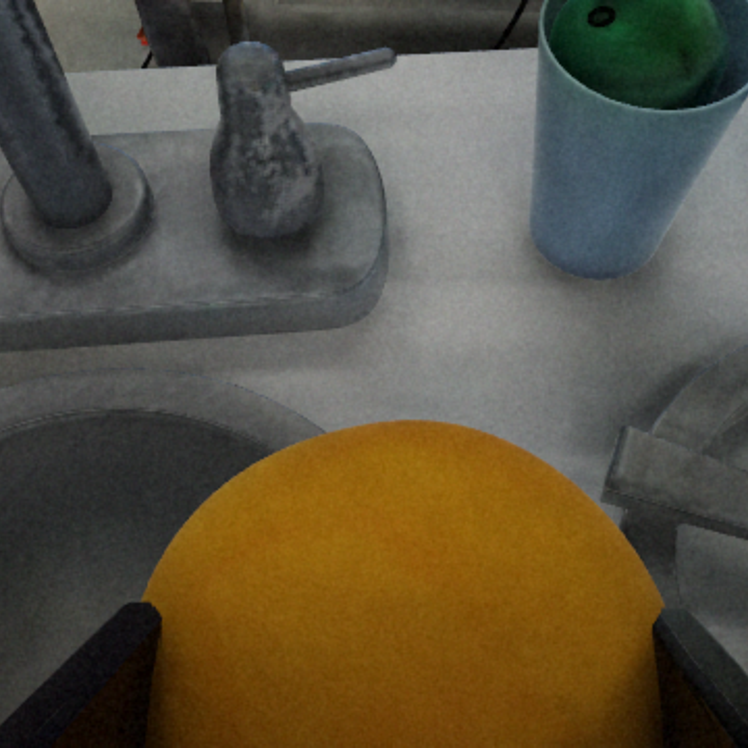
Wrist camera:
I need to center on the light blue cup seen at (638, 154). Shift left or right?
right
Please estimate the fingertips' distance from the tap knob seen at (275, 192). (Unit: cm) Roughly is fine.
14 centimeters
Teleop check: in the wrist view, should I jog up or down to line up with the light blue cup seen at (638, 154), and how far in cm? Roughly is fine.
up by 8 centimeters
Distance the end effector must still advance to draw level with the light blue cup seen at (638, 154) in cm? Roughly is fine.
9 centimeters
